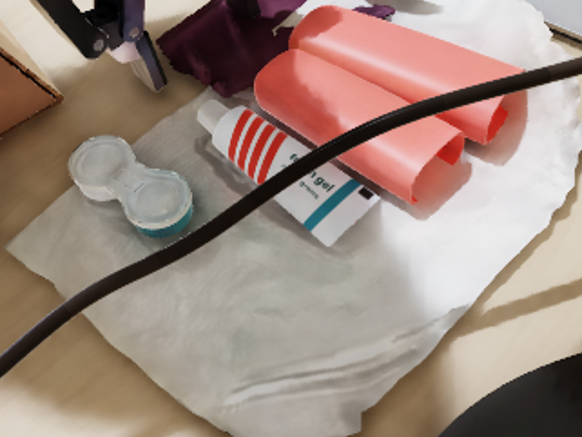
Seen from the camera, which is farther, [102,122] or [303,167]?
[102,122]

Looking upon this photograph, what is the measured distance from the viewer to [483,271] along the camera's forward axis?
343 mm

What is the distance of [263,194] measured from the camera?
292 mm

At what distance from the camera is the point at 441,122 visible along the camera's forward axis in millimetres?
371

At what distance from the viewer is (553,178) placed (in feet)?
1.198

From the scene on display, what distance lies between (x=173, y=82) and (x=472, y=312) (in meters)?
0.196

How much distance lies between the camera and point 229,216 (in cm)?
29.3

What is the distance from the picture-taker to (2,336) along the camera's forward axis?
1.164 feet

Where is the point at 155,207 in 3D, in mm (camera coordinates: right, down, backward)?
(-59, -5, -363)

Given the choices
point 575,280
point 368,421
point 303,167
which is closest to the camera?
point 303,167

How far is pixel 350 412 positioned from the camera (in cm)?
31.4

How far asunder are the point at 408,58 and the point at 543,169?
0.079 meters

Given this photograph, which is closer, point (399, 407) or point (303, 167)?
point (303, 167)

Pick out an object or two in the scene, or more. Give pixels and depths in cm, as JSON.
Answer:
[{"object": "black cable", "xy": [138, 271], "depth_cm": 29.5}]

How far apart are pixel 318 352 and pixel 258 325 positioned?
0.027 meters

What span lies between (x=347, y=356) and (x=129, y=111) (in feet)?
0.579

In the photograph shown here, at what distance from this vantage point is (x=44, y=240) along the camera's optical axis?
1.238ft

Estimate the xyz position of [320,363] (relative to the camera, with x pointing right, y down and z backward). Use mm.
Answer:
(11, 56, -329)
